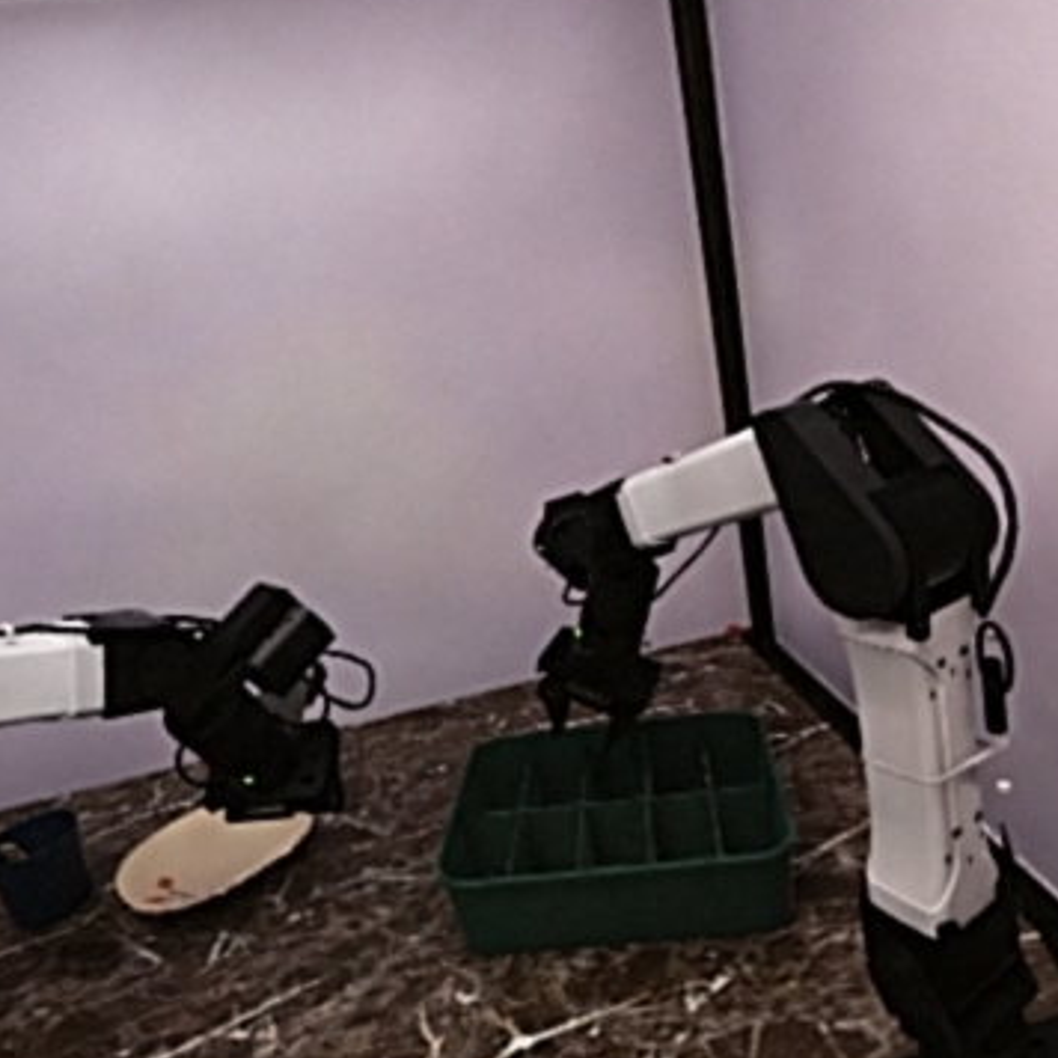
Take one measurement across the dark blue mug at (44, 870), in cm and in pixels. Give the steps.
Physical span ~ 12.0 cm
Endpoints: (19, 820), (68, 917)
Span in the image = sqrt((68 - 19)**2 + (917 - 820)**2) = 109 px
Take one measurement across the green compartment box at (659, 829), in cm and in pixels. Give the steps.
Physical span ~ 31.5 cm
Endpoints: (440, 847), (793, 818)
Span in the image = sqrt((793 - 440)**2 + (847 - 818)**2) = 354 px
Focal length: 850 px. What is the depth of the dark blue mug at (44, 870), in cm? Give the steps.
Depth = focal length * physical span / span in the image = 850 * 12.0 / 109 = 93.6 cm
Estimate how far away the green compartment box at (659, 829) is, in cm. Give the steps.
Depth = focal length * physical span / span in the image = 850 * 31.5 / 354 = 75.6 cm
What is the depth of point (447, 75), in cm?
104.8
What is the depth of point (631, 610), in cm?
70.2
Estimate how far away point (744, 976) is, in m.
0.671
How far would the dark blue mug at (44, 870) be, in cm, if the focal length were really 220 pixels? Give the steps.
Depth = focal length * physical span / span in the image = 220 * 12.0 / 109 = 24.2 cm
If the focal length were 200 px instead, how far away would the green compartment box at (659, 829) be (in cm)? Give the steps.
Depth = focal length * physical span / span in the image = 200 * 31.5 / 354 = 17.8 cm
